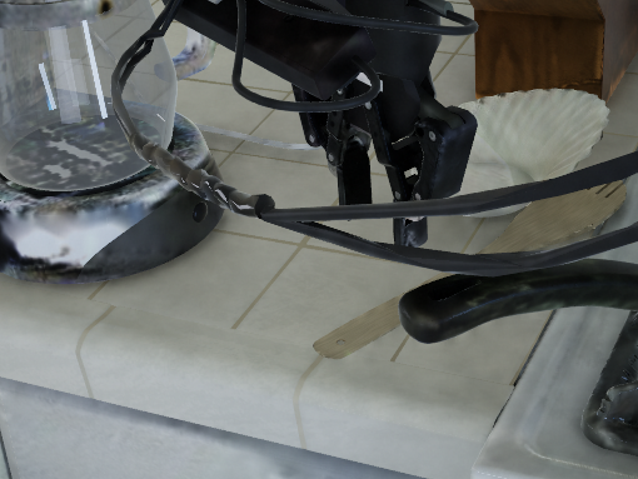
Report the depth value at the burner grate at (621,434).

The burner grate at (621,434) is at a depth of 792 mm.

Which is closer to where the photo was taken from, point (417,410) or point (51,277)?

Depth-wise, of point (417,410) and point (51,277), the nearer is point (417,410).

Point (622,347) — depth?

The depth of point (622,347) is 864 mm.

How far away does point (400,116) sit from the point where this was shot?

As far as I can tell, point (400,116) is 776 mm from the camera.

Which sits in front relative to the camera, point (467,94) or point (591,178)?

From the camera's viewpoint, the closer of point (467,94) and point (591,178) is point (591,178).

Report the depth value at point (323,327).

The camera sees point (323,327) at a depth of 910 mm.

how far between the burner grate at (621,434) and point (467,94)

Straight-line distance, the burner grate at (621,434) to point (467,94): 455 mm.

